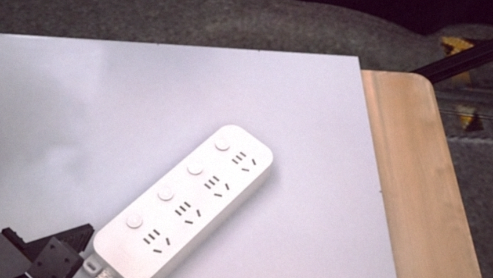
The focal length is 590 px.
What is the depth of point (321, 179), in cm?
63.0
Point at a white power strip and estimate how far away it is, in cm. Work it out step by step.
Position in the image: (180, 217)
Endpoints: (154, 184), (204, 239)
Size in pixels = √((204 - 154)² + (239 - 184)²) = 74 px
Physical size ≈ 7.3 cm
Distance = focal length · physical size / size in pixels = 590 · 7.3 / 74 = 58.2 cm
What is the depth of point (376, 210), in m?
0.614
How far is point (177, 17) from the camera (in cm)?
169.4
